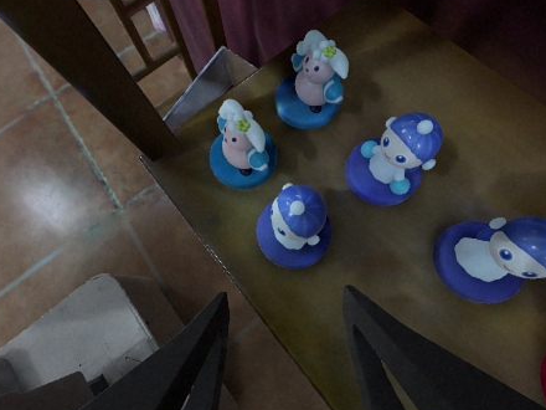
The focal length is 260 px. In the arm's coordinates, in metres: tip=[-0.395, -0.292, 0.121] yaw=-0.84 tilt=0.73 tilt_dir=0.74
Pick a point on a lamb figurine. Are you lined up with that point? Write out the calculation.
Lamb figurine: at (253, 154)
Spot straight below the gripper: (283, 296)
Error right in the image ~ -0.014 m
Error up in the image ~ 0.079 m
Image right, in the arm's axes = (cos(yaw), sin(yaw)) = (cos(-0.84), sin(-0.84)) = (0.667, -0.745)
Image up, in the arm's axes = (-sin(yaw), cos(yaw)) = (0.745, 0.667)
Move = error right * image right + error up * image up = -0.014 * (0.667, -0.745) + 0.079 * (0.745, 0.667) = (0.050, 0.063) m
Goal = tip + move = (-0.395, -0.292) + (0.050, 0.063) = (-0.345, -0.229) m
Length of the move = sqrt(0.050**2 + 0.063**2) = 0.080 m
Lined up (within 0.02 m)? 0.080 >= 0.02, so no
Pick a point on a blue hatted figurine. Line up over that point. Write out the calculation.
Blue hatted figurine: at (284, 240)
Spot straight below the gripper: (283, 296)
Error right in the image ~ 0.002 m
Error up in the image ~ 0.031 m
Image right, in the arm's axes = (cos(yaw), sin(yaw)) = (cos(-0.84), sin(-0.84)) = (0.667, -0.745)
Image up, in the arm's axes = (-sin(yaw), cos(yaw)) = (0.745, 0.667)
Move = error right * image right + error up * image up = 0.002 * (0.667, -0.745) + 0.031 * (0.745, 0.667) = (0.024, 0.019) m
Goal = tip + move = (-0.395, -0.292) + (0.024, 0.019) = (-0.371, -0.273) m
Length of the move = sqrt(0.024**2 + 0.019**2) = 0.031 m
Lined up already (within 0.02 m)? 0.031 >= 0.02, so no
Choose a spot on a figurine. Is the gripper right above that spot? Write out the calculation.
Figurine: at (319, 73)
Spot straight below the gripper: (283, 296)
Error right in the image ~ 0.026 m
Error up in the image ~ 0.125 m
Image right, in the arm's axes = (cos(yaw), sin(yaw)) = (cos(-0.84), sin(-0.84)) = (0.667, -0.745)
Image up, in the arm's axes = (-sin(yaw), cos(yaw)) = (0.745, 0.667)
Move = error right * image right + error up * image up = 0.026 * (0.667, -0.745) + 0.125 * (0.745, 0.667) = (0.110, 0.064) m
Goal = tip + move = (-0.395, -0.292) + (0.110, 0.064) = (-0.285, -0.228) m
Length of the move = sqrt(0.110**2 + 0.064**2) = 0.127 m
Lined up (within 0.02 m)? 0.127 >= 0.02, so no
